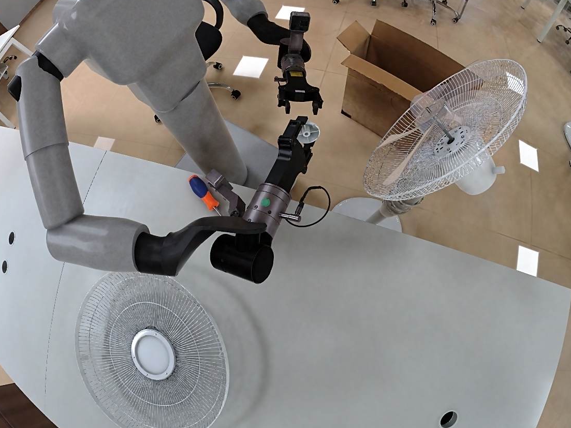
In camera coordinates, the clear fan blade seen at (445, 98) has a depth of 19.6 inches.
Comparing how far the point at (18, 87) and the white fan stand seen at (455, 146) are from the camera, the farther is the white fan stand seen at (455, 146).
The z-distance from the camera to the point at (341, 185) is 57.8 inches.
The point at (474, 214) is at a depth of 53.7 inches.
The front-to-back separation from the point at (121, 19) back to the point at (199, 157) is 22.2 inches.
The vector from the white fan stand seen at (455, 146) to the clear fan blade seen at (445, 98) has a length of 4.4 inches.
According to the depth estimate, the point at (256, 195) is 16.6 inches from the camera.
